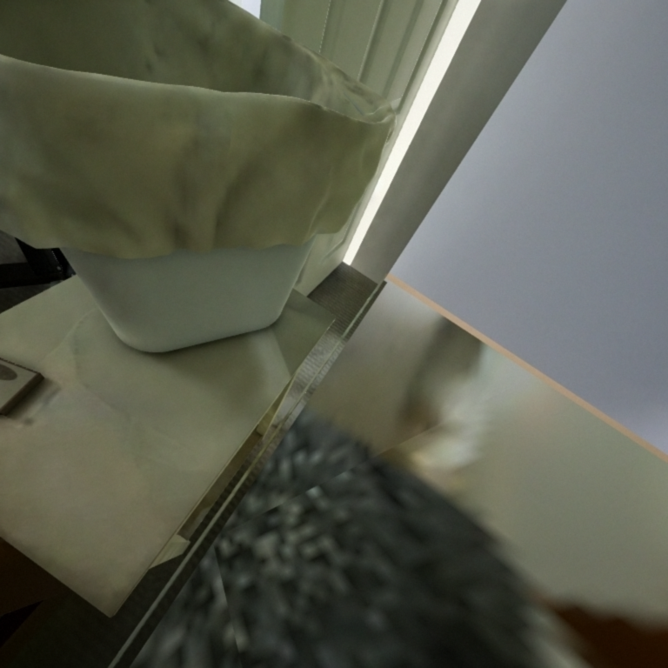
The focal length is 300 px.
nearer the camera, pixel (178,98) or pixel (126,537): pixel (178,98)
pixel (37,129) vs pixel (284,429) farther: pixel (284,429)
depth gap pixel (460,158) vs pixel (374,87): 36.1 centimetres
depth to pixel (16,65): 12.0 centimetres
